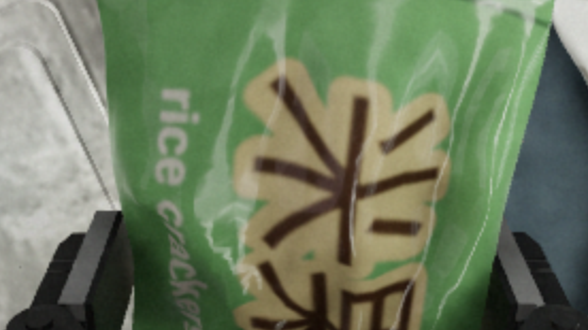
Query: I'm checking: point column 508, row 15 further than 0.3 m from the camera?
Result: no
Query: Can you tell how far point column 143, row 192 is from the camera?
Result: 16.0 cm
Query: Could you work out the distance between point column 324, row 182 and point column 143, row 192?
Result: 3.7 cm
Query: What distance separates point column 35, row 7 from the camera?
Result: 26.3 cm
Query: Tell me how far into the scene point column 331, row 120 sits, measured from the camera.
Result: 15.2 cm
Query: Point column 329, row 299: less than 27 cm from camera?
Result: yes
